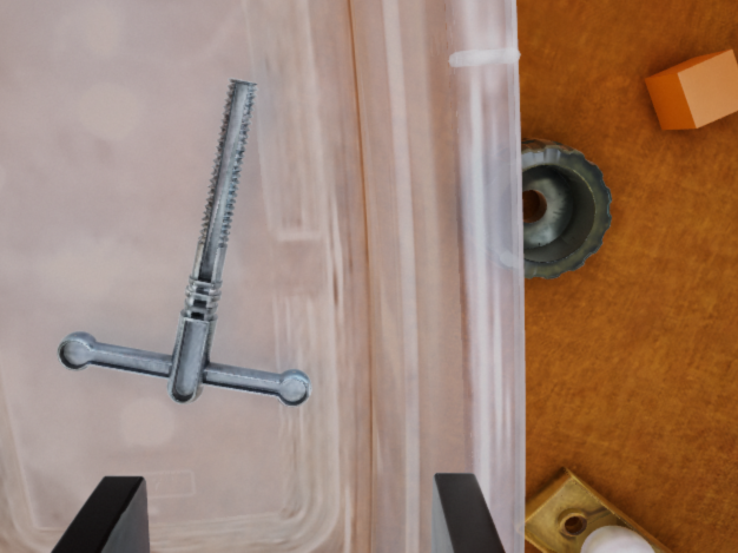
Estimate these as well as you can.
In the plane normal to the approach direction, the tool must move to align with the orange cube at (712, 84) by 16.2 cm to the right and 8.8 cm up.
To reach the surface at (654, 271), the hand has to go right.
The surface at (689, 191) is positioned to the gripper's right.
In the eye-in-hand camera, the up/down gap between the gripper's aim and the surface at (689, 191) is 4.0 cm up.
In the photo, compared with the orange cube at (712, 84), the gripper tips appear lower.
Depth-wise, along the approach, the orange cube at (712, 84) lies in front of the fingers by 15.8 cm.
